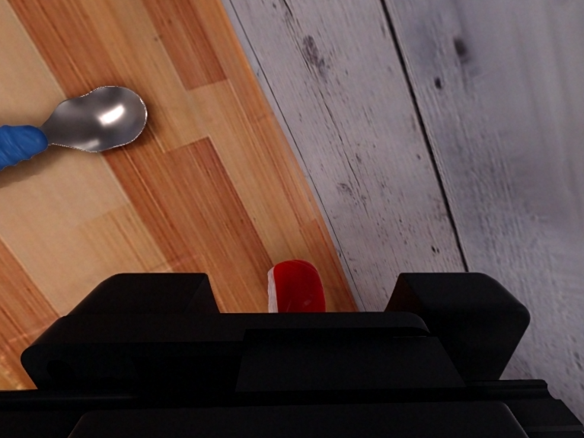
farther from lens, the surface at (x=222, y=75) or the surface at (x=319, y=280):
the surface at (x=222, y=75)
depth of the surface at (x=126, y=379):
1.6 in
distance from camera to the surface at (x=113, y=235):
6.2 in
estimated depth of the surface at (x=56, y=161):
5.7 in
camera-to-surface at (x=23, y=15) distance:
5.3 in
